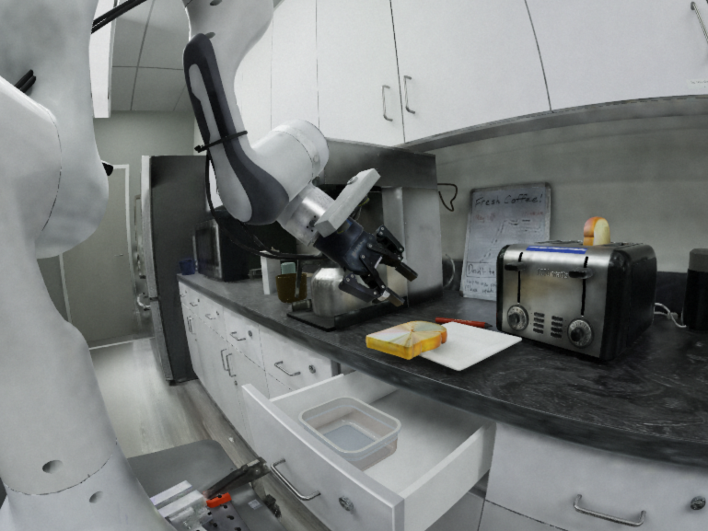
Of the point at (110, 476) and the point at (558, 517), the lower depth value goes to the point at (110, 476).
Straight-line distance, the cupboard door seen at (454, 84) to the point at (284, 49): 38.4 inches.
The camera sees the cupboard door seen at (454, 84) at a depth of 26.8 inches.
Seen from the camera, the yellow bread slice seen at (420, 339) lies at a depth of 21.1 inches.
